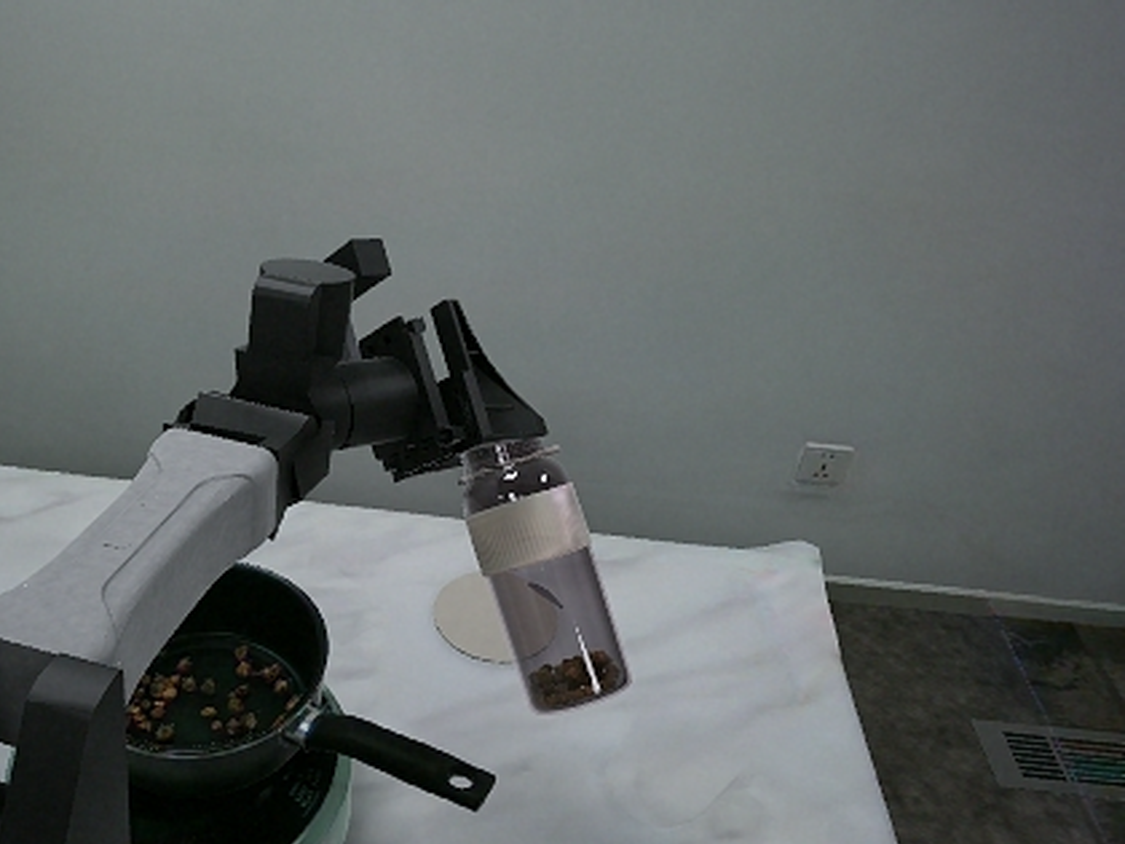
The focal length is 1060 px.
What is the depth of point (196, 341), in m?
1.937
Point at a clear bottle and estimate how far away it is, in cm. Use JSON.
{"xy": [547, 606], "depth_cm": 71.9}
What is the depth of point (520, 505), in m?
0.724
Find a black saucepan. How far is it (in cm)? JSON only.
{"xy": [285, 633], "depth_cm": 88.6}
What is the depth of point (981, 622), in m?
2.166
